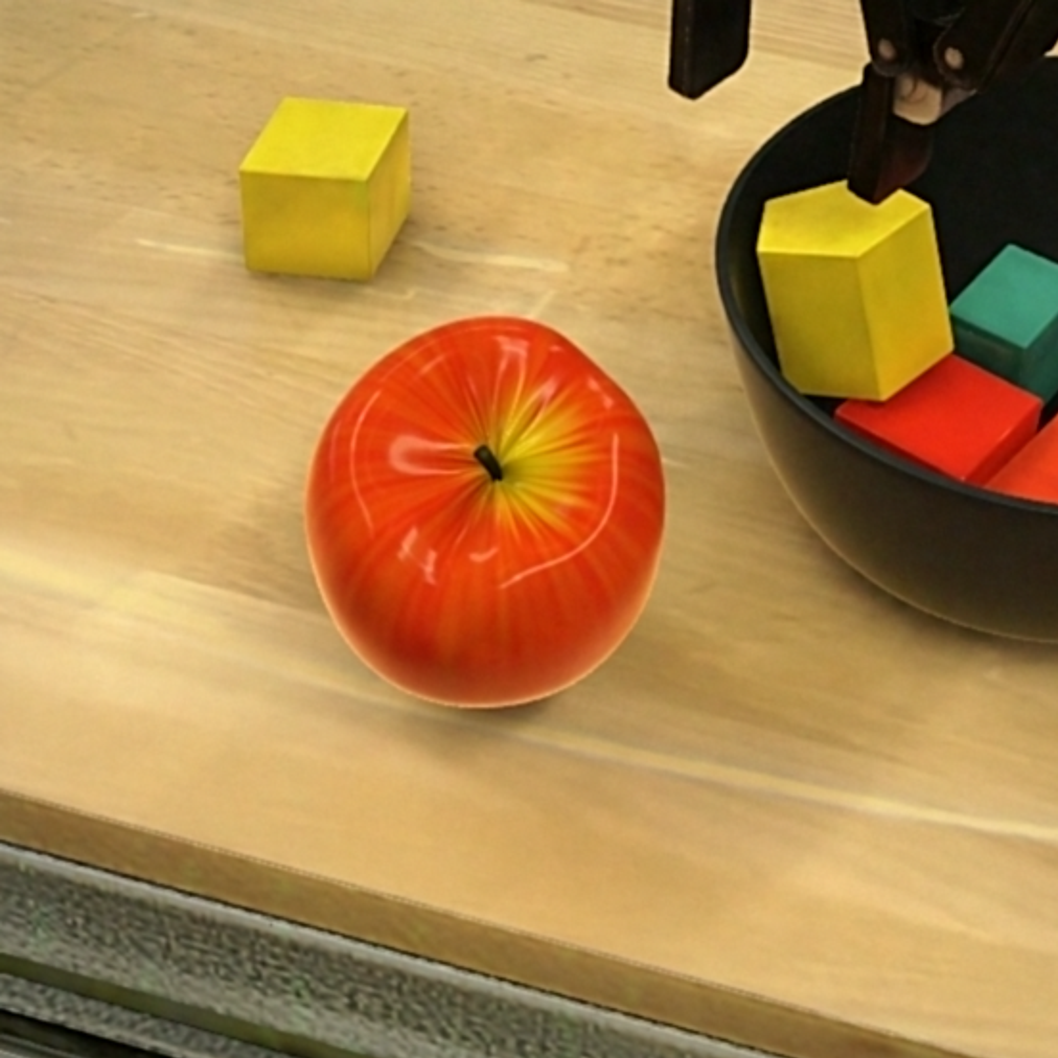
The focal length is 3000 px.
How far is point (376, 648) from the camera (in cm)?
63.3
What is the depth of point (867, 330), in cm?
69.6
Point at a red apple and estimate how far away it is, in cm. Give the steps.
Pixel: (539, 518)
Edges: (352, 647), (617, 383)
Size in the image = sqrt((617 - 352)^2 + (647 - 383)^2) = 374 px
True size: about 7.9 cm
Depth = focal length * true size / size in the image = 3000 * 7.9 / 374 = 63.4 cm
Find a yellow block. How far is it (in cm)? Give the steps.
Pixel: (351, 202)
Edges: (316, 275), (331, 101)
Size in the image = sqrt((331 - 316)^2 + (275 - 101)^2) = 175 px
True size: about 4.6 cm
Depth = focal length * true size / size in the image = 3000 * 4.6 / 175 = 78.9 cm
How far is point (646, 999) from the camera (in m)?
0.64
